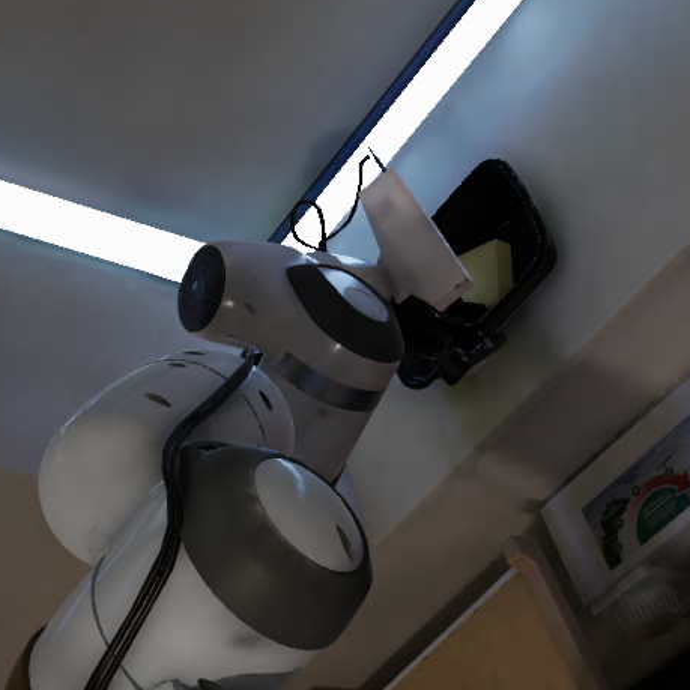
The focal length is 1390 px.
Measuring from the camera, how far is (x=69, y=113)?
138.9 cm

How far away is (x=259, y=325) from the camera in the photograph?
3.384ft

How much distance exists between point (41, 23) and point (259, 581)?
2.725 ft

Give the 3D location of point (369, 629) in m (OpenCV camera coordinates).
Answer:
(0.028, 0.328, 1.599)

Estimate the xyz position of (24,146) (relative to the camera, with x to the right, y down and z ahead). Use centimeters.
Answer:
(-32.6, -20.2, 140.4)

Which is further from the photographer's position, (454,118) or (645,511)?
(454,118)

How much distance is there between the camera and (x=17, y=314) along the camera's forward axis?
4.376 feet

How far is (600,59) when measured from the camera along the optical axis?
4.323 feet

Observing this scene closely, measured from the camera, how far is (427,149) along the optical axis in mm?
1492

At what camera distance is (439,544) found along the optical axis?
1.498 meters

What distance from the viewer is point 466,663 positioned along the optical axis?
139.9 cm

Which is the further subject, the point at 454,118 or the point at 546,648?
the point at 454,118

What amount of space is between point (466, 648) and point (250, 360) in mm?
682

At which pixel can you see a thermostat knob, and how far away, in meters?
[662, 609], 1.370 meters

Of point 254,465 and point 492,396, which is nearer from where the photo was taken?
point 254,465

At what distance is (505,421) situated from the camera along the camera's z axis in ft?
4.326

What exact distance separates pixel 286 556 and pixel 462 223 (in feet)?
2.665

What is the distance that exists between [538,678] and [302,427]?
44.4 centimetres
